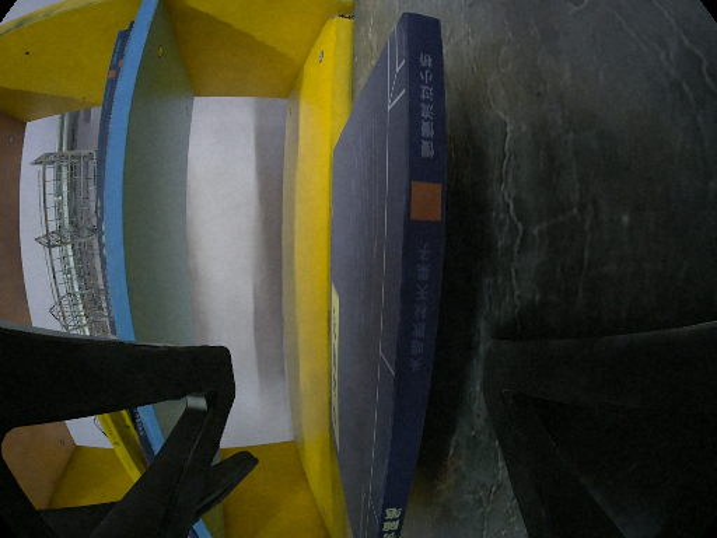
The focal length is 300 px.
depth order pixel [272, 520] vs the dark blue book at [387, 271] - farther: Pixel [272, 520].
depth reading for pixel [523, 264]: 6 cm.
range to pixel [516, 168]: 6 cm.
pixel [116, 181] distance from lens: 12 cm.
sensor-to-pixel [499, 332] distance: 7 cm.
